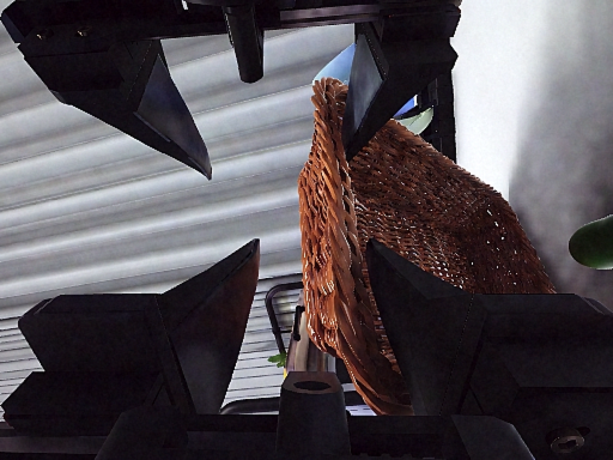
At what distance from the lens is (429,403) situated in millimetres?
82

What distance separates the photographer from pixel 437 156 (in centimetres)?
24.8

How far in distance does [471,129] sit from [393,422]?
43.7 cm

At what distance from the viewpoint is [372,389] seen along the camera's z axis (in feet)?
0.30

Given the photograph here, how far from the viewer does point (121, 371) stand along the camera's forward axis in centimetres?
6.3

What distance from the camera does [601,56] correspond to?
19.2 cm

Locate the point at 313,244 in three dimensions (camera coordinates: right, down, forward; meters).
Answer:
(0.004, 0.009, 0.173)

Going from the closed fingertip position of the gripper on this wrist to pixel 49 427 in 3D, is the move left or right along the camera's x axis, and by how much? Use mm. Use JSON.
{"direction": "left", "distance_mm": 56}

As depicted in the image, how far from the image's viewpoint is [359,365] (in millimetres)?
95

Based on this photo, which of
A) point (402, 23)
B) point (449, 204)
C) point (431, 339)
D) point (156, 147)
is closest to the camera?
point (431, 339)

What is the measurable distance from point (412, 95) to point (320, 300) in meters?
0.11

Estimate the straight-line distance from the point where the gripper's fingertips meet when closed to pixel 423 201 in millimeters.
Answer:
181

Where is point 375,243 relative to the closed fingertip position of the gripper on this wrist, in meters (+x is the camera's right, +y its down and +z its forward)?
(0.026, -0.004, -0.014)

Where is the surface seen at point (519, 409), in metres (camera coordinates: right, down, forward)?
(0.036, 0.030, 0.049)

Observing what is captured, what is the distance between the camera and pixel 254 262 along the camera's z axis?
0.385 ft

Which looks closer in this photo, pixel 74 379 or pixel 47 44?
pixel 74 379

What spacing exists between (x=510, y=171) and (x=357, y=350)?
0.32 meters

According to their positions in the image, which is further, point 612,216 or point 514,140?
point 514,140

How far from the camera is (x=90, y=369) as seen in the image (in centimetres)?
6.3

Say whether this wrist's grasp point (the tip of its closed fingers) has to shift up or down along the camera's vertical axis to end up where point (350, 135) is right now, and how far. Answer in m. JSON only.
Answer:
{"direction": "up", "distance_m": 0.061}

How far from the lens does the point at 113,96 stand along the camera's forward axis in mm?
106

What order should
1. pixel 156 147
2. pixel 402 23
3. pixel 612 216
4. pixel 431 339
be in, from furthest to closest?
pixel 612 216, pixel 156 147, pixel 402 23, pixel 431 339

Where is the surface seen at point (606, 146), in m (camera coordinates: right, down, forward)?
(0.208, -0.058, 0.200)

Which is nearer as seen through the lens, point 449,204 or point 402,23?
point 402,23

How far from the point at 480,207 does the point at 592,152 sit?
11.0 cm

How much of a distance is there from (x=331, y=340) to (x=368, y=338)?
4.0 centimetres

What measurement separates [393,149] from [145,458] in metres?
0.23
